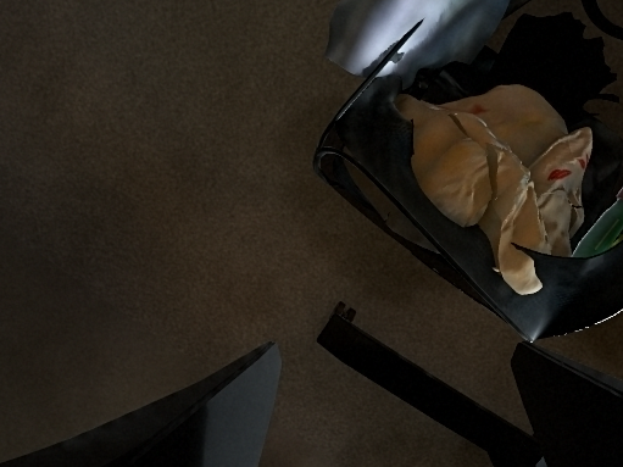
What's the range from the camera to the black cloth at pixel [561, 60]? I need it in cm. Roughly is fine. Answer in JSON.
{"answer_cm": 47}
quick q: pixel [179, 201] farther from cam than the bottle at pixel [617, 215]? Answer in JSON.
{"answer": true}
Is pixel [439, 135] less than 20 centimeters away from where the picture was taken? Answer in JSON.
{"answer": false}
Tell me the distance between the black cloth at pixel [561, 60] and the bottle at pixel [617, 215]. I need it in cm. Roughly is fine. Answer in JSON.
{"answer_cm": 22}
